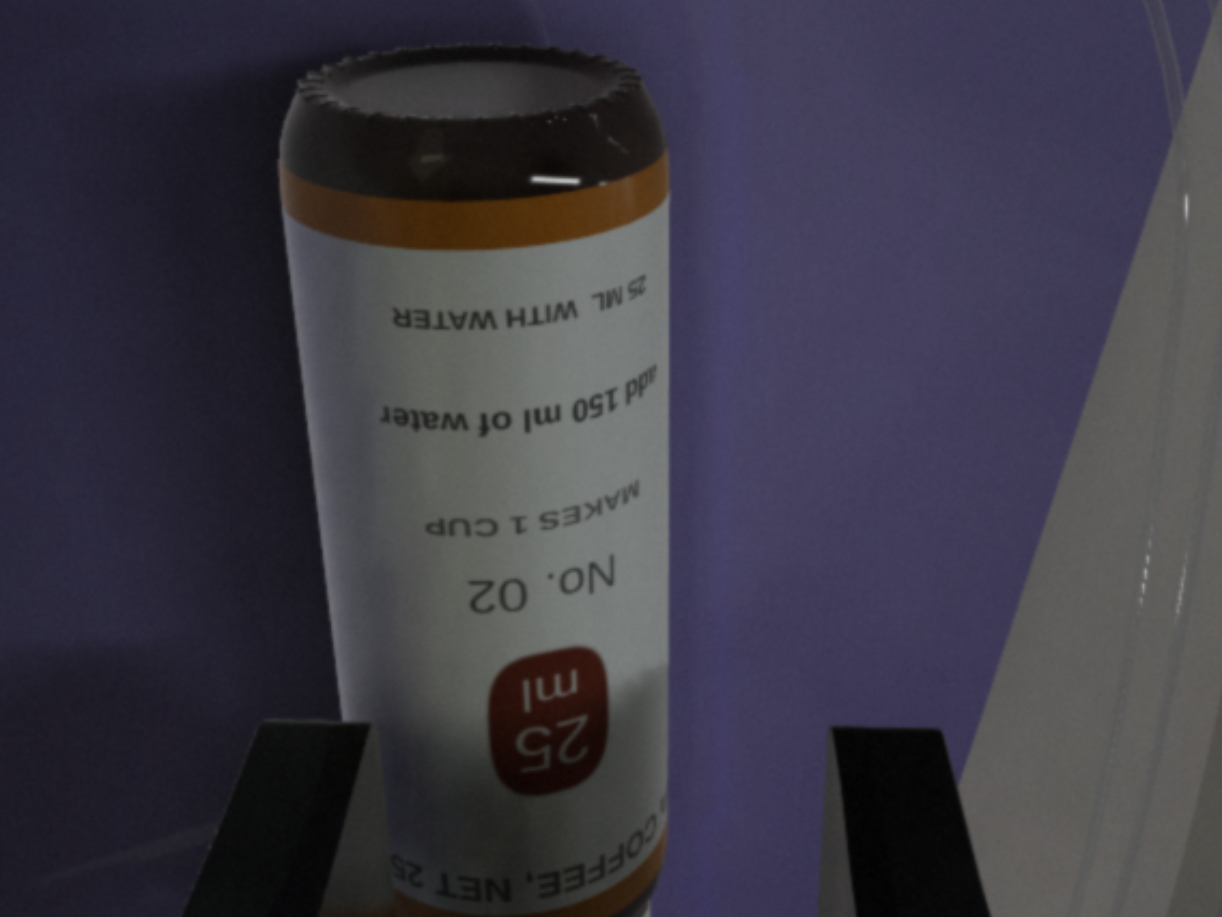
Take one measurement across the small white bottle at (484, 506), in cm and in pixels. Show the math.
True size ≈ 2.3 cm
Edge pixels: (318, 506), (668, 506)
Size in pixels = 668 − 318 = 350 px
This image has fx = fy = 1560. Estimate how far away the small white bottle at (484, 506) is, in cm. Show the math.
Depth = focal length × true size / size in pixels = 1560 × 2.3 / 350 = 10.3 cm
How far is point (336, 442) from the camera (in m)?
0.097
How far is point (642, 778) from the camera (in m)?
0.112
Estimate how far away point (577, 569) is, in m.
0.099
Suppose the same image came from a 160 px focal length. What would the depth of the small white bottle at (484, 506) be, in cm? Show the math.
Depth = focal length × true size / size in pixels = 160 × 2.3 / 350 = 1.1 cm
